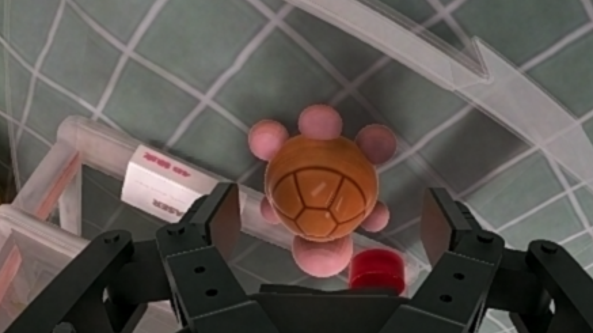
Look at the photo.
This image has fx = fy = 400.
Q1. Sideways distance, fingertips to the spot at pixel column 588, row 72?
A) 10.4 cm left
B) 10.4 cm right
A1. B

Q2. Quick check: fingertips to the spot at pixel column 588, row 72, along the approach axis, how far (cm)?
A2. 0.6 cm

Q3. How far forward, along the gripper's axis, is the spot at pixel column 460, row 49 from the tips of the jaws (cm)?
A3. 0.9 cm

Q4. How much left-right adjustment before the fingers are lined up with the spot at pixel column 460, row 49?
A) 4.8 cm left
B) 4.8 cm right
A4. B

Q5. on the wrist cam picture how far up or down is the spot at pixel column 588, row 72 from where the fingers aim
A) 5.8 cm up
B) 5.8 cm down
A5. A

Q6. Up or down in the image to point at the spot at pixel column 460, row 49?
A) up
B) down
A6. A

